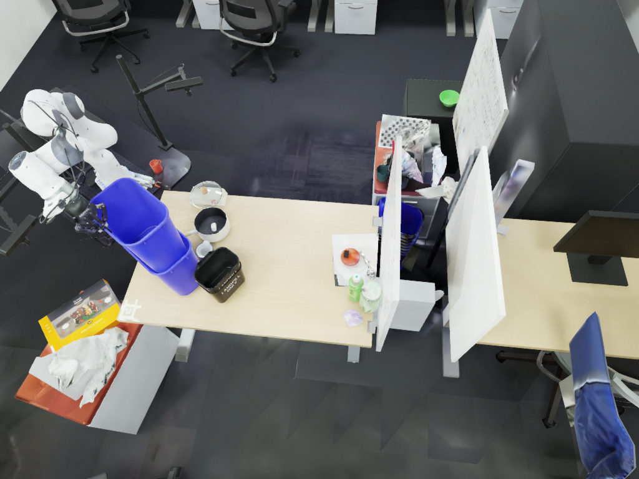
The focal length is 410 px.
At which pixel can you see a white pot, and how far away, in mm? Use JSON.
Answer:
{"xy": [224, 224], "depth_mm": 2098}

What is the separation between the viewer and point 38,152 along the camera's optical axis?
1.294 metres

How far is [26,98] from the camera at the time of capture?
1.449 metres

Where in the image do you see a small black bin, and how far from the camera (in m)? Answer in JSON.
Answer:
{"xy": [224, 289], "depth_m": 1.791}

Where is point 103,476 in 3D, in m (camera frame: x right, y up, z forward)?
(-0.890, -0.980, 1.692)

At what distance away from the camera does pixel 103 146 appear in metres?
1.916

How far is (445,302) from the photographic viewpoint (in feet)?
8.502

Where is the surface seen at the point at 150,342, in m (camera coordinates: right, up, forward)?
(-0.909, -0.553, 2.207)

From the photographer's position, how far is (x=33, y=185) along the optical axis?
124.1 cm

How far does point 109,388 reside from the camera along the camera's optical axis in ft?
6.403

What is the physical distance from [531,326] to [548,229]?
0.524 meters

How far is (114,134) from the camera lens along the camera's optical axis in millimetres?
1923

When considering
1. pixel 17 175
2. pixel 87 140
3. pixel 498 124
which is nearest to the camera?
pixel 17 175

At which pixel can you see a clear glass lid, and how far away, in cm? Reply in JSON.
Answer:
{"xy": [198, 197], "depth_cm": 209.5}

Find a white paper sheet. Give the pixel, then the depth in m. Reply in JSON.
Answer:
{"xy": [339, 272], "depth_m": 1.941}

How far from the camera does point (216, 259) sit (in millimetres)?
1831

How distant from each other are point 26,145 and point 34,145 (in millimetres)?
653

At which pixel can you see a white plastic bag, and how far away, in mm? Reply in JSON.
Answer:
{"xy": [90, 355], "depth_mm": 1786}

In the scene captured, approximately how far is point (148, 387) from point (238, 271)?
3.478 ft

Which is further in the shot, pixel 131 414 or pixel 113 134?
pixel 131 414

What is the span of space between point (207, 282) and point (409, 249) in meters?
1.167
